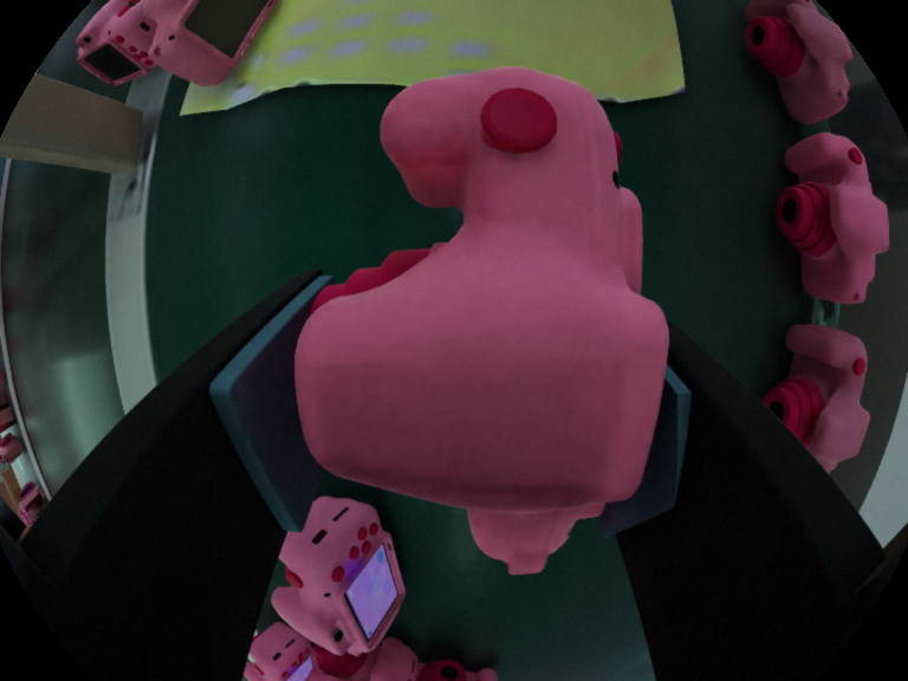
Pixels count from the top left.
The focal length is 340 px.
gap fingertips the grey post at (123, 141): 20.7 cm
